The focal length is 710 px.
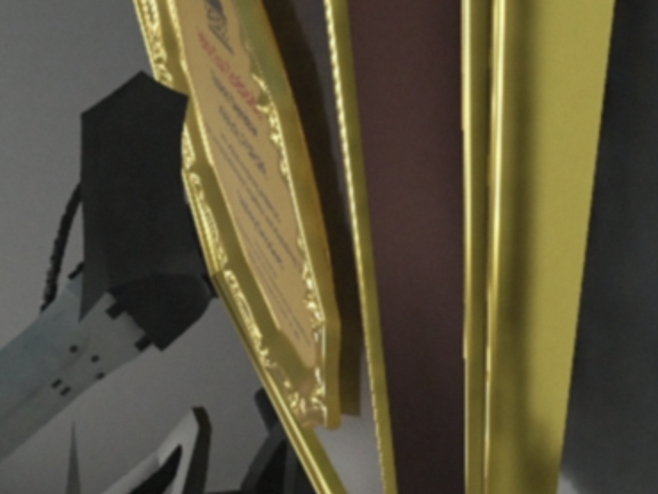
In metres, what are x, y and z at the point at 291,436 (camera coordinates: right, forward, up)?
(-0.012, 0.236, -0.063)

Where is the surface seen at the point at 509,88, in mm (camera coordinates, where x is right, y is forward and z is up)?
(16, 64, 14)

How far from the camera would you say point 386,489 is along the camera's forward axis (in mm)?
126

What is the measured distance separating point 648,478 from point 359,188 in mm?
101

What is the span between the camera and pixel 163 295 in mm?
560

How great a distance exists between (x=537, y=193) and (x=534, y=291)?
0.040 feet

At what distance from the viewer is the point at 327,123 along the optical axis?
118mm

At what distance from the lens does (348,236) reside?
0.412ft

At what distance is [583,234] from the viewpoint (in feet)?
0.243

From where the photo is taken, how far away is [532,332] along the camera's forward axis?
0.079m

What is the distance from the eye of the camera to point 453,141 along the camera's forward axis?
0.079m

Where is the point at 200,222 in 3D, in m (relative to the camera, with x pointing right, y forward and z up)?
(-0.052, 0.310, 0.009)

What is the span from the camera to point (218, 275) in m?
0.318

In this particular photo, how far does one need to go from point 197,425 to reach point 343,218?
0.544 ft

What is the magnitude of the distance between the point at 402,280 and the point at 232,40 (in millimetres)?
89

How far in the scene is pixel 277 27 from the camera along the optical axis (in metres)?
0.130

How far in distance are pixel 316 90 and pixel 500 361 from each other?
58mm
